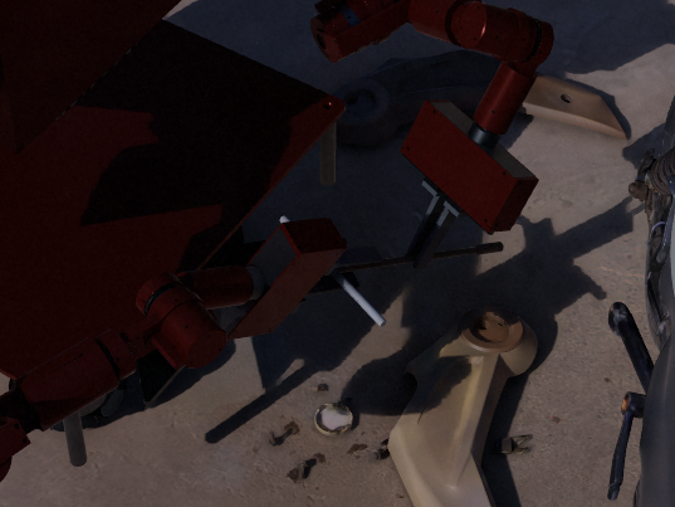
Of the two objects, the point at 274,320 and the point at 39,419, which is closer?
the point at 39,419

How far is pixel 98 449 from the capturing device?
229.2 cm

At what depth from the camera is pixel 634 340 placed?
2.172m

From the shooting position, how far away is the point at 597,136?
8.655 feet

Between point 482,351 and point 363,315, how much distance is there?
0.615ft

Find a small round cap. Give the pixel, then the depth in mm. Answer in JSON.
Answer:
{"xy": [331, 413], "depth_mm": 2329}

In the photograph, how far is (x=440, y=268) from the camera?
249.2 cm

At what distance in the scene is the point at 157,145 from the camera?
2270mm

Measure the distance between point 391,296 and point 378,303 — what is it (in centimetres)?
2.1

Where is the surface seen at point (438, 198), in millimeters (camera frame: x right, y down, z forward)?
(118, -65, 2184)

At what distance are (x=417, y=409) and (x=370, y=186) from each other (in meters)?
0.419

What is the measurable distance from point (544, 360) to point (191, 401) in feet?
1.491

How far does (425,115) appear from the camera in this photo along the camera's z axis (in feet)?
7.138

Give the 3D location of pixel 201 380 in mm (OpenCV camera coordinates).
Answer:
(-173, 162, 2365)

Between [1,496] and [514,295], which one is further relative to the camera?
[514,295]

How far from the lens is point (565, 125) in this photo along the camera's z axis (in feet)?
8.709

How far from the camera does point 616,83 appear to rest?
8.904 ft

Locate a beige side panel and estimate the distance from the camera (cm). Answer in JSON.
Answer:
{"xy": [446, 435], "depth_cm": 226.0}

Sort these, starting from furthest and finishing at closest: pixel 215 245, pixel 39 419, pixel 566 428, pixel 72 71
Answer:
pixel 566 428, pixel 215 245, pixel 72 71, pixel 39 419
